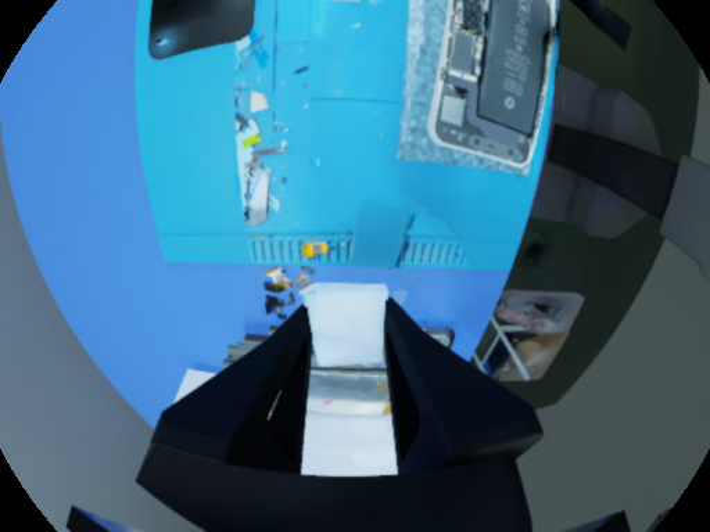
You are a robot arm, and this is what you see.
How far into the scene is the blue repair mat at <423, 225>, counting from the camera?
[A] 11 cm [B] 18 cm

[B]

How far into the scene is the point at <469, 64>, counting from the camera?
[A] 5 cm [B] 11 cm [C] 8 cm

[B]

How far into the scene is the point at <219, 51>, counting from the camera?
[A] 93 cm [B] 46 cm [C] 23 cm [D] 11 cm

[D]

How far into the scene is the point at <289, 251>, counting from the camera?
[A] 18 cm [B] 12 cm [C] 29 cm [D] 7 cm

[A]

